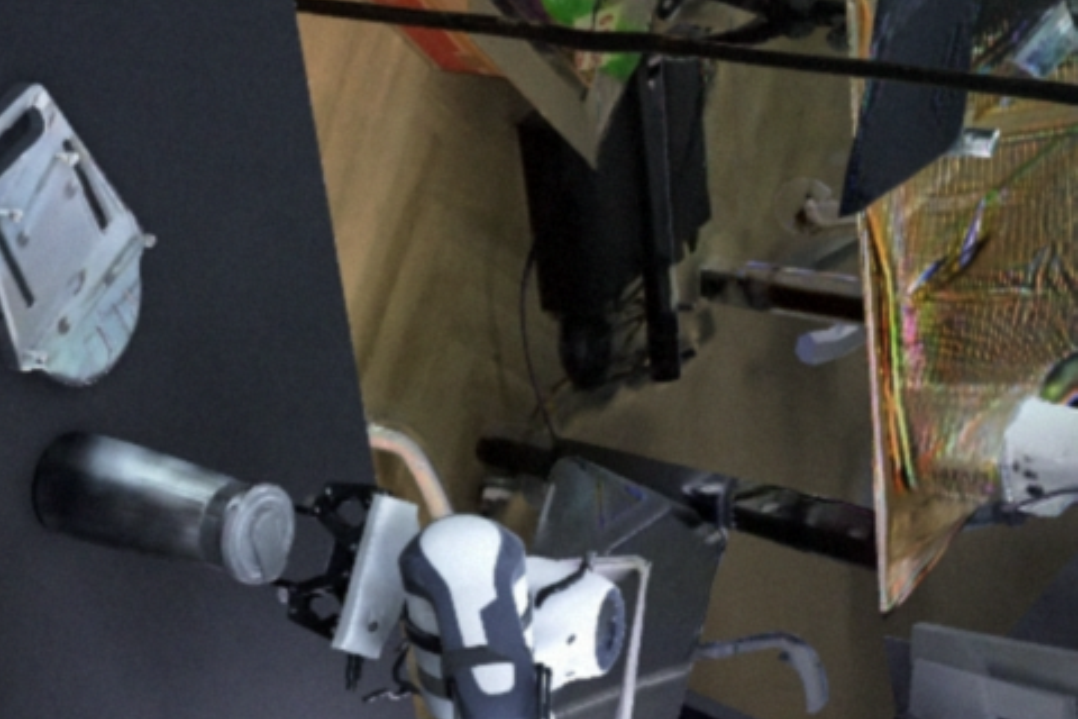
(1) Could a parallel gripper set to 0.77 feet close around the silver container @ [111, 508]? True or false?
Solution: True
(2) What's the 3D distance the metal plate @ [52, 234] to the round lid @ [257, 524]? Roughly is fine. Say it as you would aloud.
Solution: One foot
